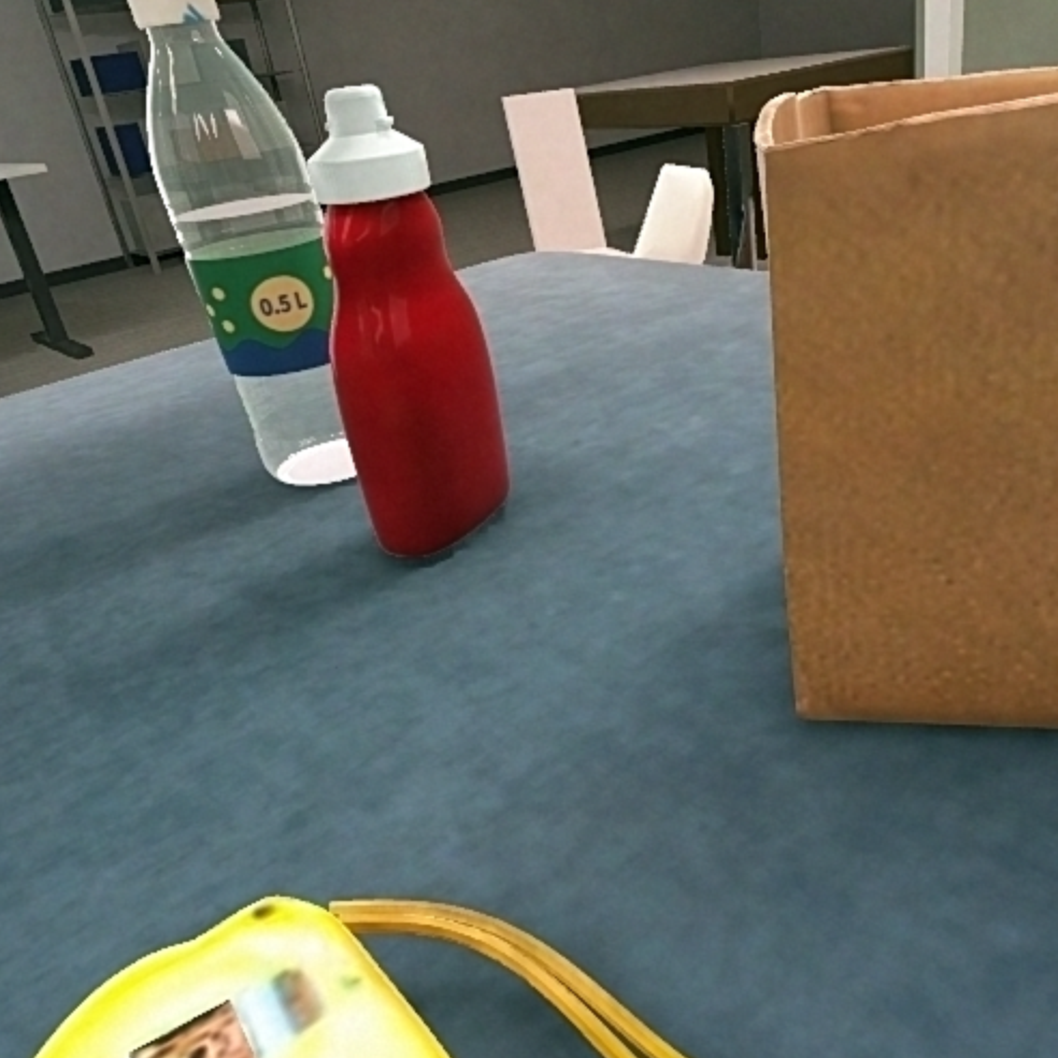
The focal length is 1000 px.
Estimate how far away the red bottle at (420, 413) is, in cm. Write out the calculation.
Actual size ≈ 13.5 cm
Opposite edges: (378, 200), (447, 548)
Size in the image = √((447 - 378)² + (548 - 200)²) = 355 px
Depth = focal length · actual size / size in the image = 1000 · 13.5 / 355 = 38.0 cm
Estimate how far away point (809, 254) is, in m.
0.225
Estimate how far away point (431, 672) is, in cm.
33.2
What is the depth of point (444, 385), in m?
0.384
